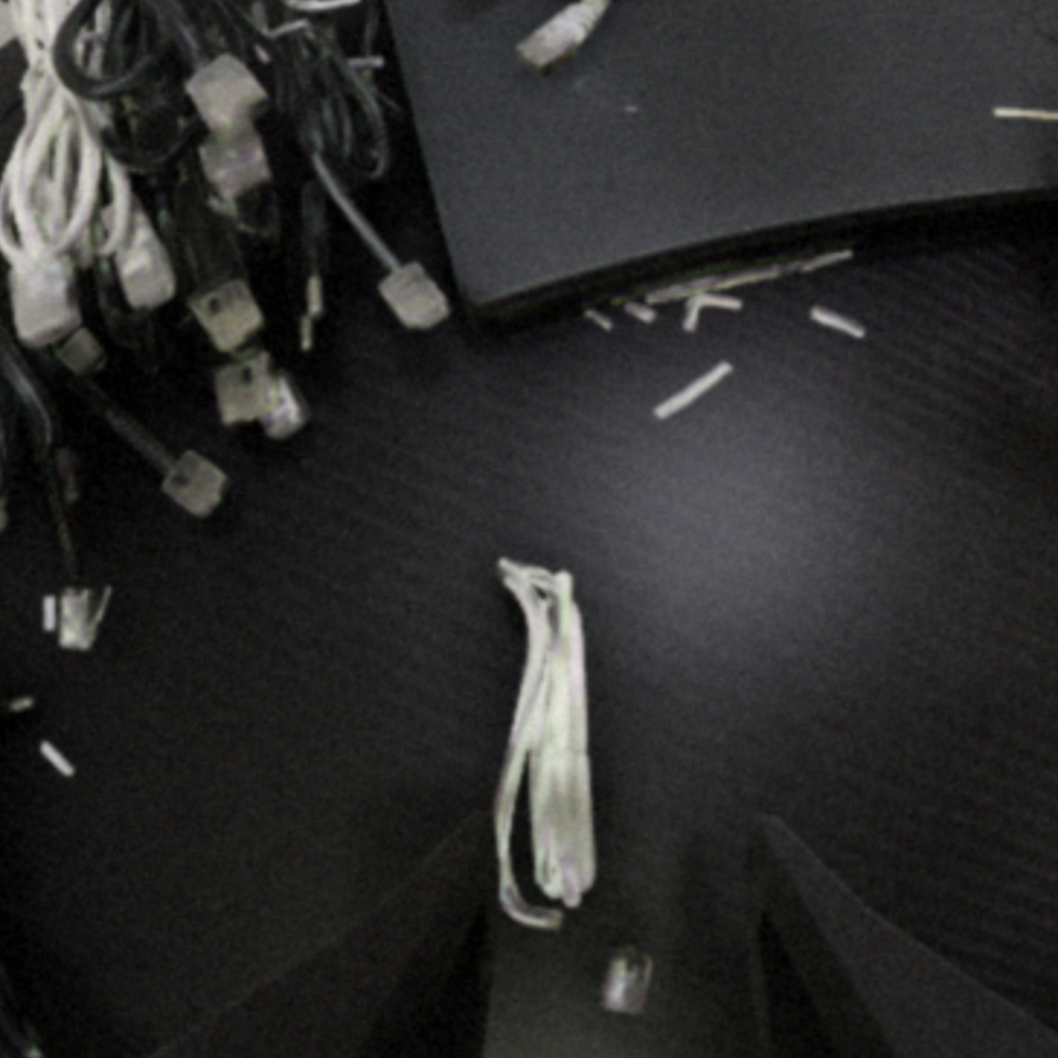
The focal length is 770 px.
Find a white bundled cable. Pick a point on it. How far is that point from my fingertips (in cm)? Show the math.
Where the fingertips would meet: at (623, 843), depth ≈ 11.7 cm
White bundled cable: at (550, 722), depth ≈ 14.5 cm
Forward = object depth − fingertip depth = 14.5 − 11.7 = 2.8 cm
Right of the fingertips ≈ -1.3 cm
Down from the fingertips ≈ -1.5 cm
Straight-line distance = √(forward² + right² + down²) = √(2.8² + (-1.3)² + (-1.5)²) = 3.4 cm
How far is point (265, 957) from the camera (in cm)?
16.6
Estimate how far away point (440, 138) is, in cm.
15.3
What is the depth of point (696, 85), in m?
0.15
